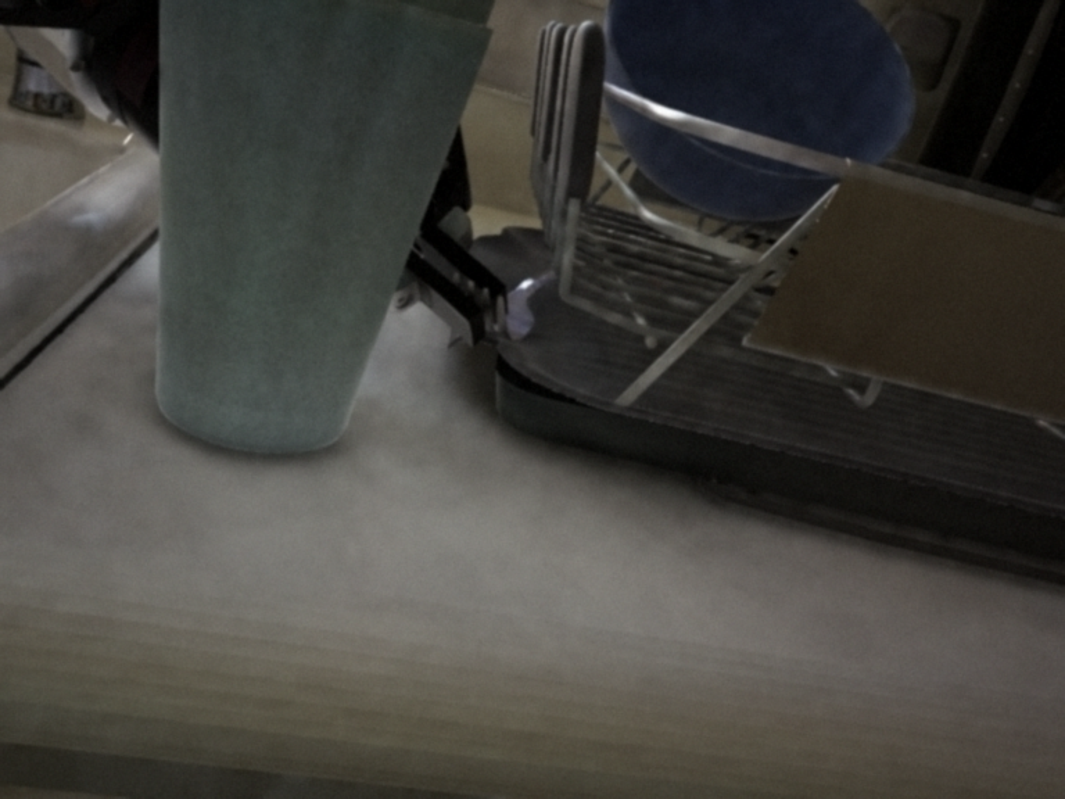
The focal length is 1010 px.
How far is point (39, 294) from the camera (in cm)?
32.8
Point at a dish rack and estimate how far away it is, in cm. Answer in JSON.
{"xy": [719, 375], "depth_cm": 42.4}
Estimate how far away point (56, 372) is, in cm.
30.6
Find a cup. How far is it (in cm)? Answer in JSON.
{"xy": [284, 297], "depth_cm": 26.7}
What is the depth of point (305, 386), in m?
0.28
